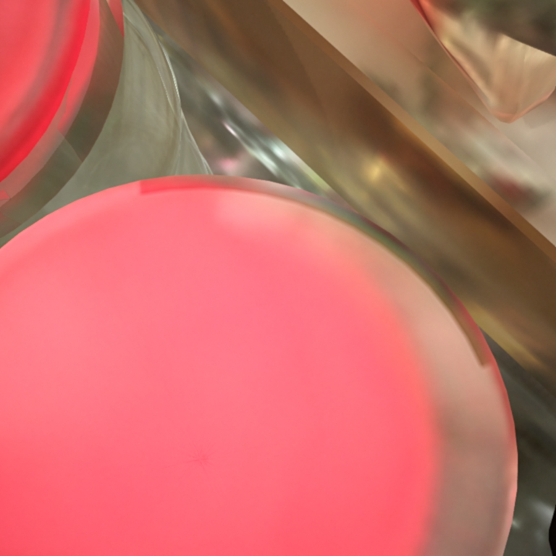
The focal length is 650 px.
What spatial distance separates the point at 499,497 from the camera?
0.072 metres

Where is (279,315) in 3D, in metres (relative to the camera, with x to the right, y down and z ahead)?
(0.000, 0.004, 0.075)

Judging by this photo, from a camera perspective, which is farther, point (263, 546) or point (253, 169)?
point (253, 169)

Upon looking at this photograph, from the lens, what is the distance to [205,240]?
2.98 inches

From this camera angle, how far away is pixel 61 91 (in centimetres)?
8.3

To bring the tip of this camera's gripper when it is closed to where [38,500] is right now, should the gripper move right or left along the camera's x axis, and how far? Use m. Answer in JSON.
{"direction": "left", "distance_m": 0.028}

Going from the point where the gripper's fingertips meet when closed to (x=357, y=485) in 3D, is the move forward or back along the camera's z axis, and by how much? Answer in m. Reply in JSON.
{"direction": "back", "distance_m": 0.034}

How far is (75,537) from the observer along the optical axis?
7.2 centimetres

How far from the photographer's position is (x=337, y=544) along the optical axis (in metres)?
0.072

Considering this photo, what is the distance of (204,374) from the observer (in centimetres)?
7.4

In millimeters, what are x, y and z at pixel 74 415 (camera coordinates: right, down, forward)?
(-23, 16, 74)

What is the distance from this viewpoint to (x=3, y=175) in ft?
0.270

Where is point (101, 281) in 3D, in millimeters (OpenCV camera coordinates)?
(-21, 0, 75)

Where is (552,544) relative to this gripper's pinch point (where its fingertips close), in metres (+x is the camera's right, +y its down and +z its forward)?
(0.044, 0.007, 0.000)

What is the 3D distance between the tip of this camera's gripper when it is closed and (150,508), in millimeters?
40

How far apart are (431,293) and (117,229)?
37mm

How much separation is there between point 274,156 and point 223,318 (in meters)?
0.131

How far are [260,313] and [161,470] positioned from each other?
2.1cm

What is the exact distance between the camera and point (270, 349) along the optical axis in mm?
74

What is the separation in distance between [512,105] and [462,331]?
0.097ft

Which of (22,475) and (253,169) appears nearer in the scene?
(22,475)

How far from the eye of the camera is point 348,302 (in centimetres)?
7.5

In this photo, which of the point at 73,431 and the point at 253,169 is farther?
the point at 253,169

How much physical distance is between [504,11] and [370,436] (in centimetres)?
4.7

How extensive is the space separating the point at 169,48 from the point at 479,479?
167mm
